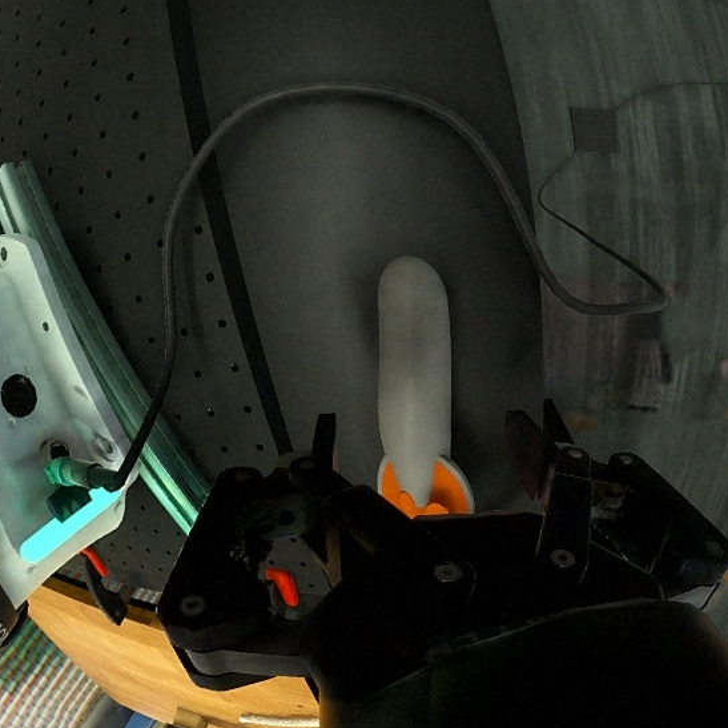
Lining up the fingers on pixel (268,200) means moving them 69 millimetres left and 98 millimetres up.
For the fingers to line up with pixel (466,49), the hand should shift 24 millimetres right.
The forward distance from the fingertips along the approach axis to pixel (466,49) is 30 millimetres.
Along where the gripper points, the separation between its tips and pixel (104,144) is 58 millimetres.
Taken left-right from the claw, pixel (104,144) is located 165 millimetres left.
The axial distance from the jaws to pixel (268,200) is 56 millimetres.
